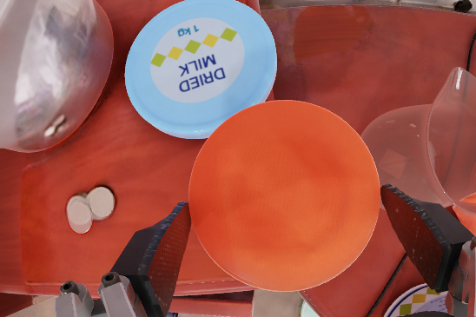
pre-approach gripper alignment for the small off-white disc near [100, 207] (centimetres):
left: 14, down: 4
the small off-white disc near [100, 207] offset from fingertips along pointing direction (centimetres):
6
